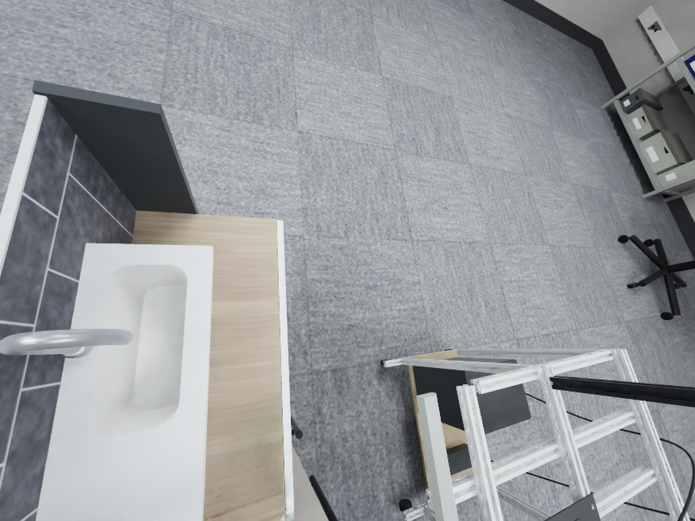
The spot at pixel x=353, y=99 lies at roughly 135.4 cm from the camera.
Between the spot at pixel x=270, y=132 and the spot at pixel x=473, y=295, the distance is 117.6 cm.
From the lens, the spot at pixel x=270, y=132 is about 112.7 cm away.
